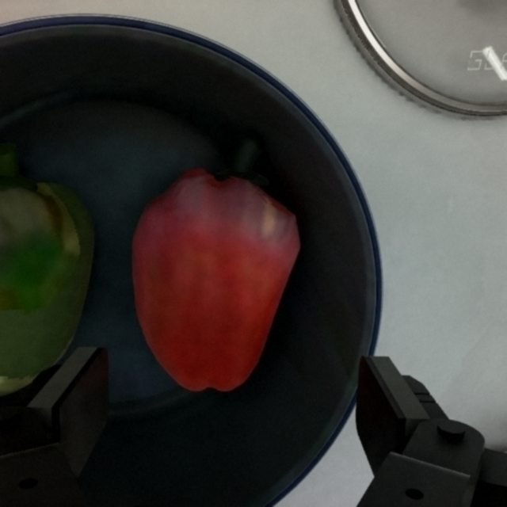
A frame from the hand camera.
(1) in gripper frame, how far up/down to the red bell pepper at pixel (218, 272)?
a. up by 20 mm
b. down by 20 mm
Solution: a.
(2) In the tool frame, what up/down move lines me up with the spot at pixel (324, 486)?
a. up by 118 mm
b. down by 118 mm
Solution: b.
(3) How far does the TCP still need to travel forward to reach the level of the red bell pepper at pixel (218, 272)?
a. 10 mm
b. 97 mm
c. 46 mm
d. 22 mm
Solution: c.
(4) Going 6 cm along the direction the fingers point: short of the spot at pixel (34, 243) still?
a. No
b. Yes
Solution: a.
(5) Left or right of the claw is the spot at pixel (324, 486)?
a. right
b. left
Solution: a.
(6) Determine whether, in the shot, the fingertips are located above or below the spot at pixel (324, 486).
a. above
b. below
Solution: a.
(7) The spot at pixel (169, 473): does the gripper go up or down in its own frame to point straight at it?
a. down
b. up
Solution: a.
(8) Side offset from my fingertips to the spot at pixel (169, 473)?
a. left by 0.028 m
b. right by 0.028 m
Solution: a.
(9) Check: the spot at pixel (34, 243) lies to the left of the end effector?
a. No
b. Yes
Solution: b.
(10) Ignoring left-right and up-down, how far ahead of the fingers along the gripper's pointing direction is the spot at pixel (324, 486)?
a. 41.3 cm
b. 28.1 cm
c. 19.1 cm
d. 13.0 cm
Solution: d.
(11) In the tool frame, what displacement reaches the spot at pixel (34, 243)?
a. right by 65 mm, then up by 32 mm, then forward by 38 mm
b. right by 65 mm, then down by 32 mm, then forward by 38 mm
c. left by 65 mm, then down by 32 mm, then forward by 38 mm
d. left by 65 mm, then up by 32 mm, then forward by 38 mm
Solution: d.
